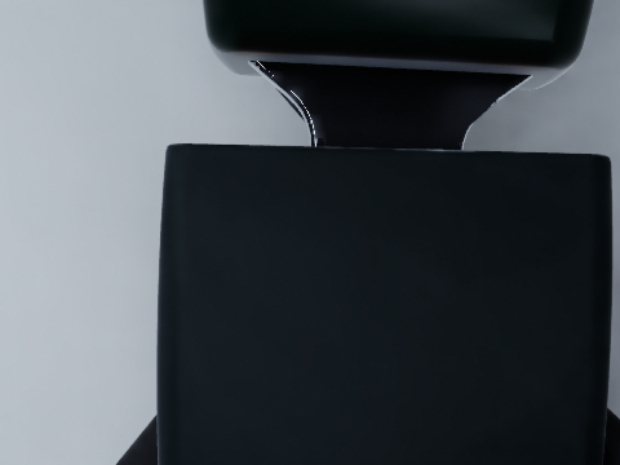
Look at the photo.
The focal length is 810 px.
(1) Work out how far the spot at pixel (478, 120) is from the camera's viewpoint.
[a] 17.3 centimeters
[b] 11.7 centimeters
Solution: [a]
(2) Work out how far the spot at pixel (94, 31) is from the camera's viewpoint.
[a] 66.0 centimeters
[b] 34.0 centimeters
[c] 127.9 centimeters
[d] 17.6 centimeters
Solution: [d]
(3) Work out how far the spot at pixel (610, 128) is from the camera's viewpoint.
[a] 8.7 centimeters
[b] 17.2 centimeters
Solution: [b]
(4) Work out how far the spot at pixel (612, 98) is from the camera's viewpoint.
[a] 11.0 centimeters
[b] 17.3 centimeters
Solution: [b]
